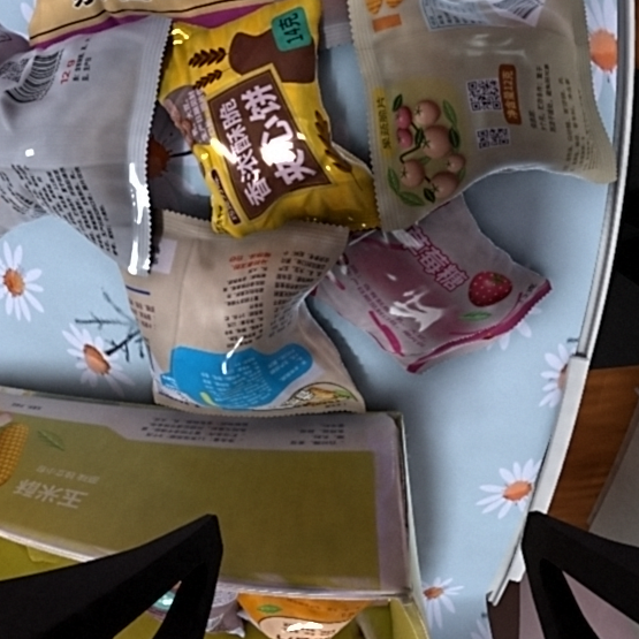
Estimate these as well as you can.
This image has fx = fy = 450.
Tell me the distance from the viewpoint to point [464, 398]. Say it as you would aloud. -> two hundred fifty-seven millimetres
The grey white snack bag at [36, 144] is how far from the camera? Say it as you would aloud. -> one hundred thirty-one millimetres
Is point [537, 20] at a shallower depth than point [183, 204]? -> yes
Check: point [65, 342] nearer than 600 millimetres to camera? -> yes
Taking depth into account, what's the distance between point [65, 342] and the grey white snack bag at [36, 144]? Say it as you would aloud. -> one hundred sixty-five millimetres
